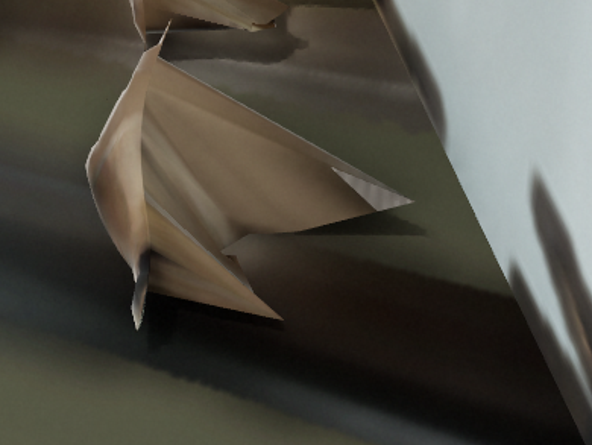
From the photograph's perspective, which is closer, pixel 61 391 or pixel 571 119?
pixel 571 119

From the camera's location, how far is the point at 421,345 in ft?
3.330

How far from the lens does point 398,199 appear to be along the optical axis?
3.405 feet

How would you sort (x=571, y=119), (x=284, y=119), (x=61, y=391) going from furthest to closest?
1. (x=284, y=119)
2. (x=61, y=391)
3. (x=571, y=119)

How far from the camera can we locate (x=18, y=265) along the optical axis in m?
1.038

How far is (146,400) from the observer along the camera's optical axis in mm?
995

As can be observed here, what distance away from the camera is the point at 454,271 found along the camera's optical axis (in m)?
1.040

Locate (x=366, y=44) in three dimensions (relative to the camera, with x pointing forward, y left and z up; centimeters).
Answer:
(112.3, -2.7, 6.7)

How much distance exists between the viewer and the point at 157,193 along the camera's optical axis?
1024mm

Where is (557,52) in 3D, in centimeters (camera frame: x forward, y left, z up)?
(93.7, -8.2, 5.3)

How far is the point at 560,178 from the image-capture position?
0.958 meters

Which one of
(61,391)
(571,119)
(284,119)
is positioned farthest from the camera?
(284,119)

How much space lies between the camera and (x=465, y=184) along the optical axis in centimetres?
106.6

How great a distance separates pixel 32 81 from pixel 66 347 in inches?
5.29

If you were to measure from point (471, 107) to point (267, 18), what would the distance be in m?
0.100

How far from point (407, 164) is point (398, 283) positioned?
0.195ft

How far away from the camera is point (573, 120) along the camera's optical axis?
935 millimetres

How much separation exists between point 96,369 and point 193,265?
48 millimetres

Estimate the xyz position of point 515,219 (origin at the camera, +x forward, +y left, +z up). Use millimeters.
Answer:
(1014, -75, 1)

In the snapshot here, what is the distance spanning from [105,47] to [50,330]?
0.145m

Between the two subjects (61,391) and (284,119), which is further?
(284,119)

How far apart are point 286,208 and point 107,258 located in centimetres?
6.5

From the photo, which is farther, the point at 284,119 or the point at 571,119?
the point at 284,119
